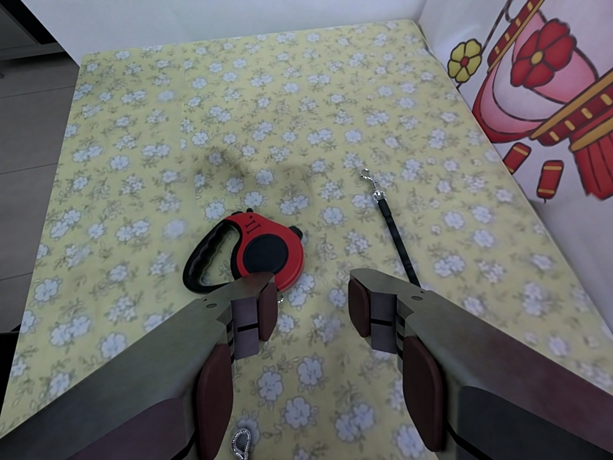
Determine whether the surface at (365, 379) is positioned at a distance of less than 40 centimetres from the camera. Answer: yes
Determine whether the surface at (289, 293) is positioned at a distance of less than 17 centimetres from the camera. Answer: no
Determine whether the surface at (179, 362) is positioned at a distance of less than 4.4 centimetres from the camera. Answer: no
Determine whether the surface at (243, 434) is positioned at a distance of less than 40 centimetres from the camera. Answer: yes
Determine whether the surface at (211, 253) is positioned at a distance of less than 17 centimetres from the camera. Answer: no
